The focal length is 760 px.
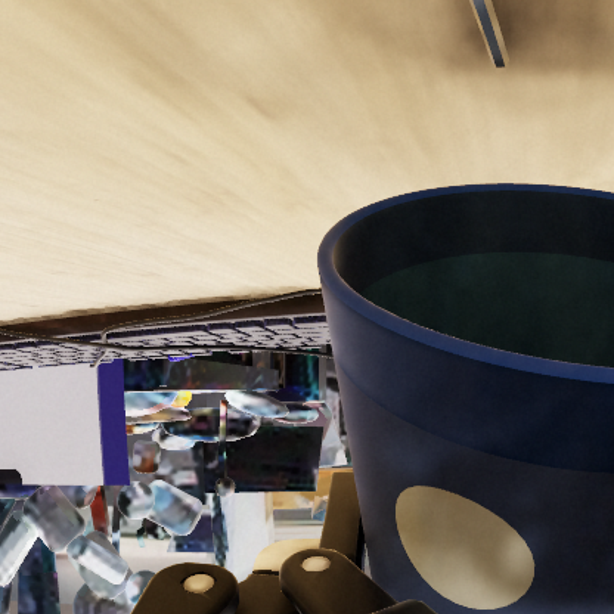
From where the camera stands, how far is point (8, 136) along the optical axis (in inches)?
6.64

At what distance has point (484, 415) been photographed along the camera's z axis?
9.0 cm

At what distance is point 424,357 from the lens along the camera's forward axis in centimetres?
9.2

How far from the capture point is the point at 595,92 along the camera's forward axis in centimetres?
15.2

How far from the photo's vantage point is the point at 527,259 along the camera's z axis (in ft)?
0.53

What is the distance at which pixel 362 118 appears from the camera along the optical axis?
0.17 m

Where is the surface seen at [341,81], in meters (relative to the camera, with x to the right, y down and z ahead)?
(0.006, -0.047, 0.152)

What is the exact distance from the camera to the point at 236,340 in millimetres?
522

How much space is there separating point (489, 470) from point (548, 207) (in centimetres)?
8.0

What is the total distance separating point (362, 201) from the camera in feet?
0.83

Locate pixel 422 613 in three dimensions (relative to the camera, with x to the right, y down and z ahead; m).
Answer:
(0.015, 0.040, 0.093)

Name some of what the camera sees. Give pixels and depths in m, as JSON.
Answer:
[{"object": "dark blue cup", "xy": [574, 487], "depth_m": 0.089}, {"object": "hex key", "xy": [495, 49], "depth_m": 0.128}]
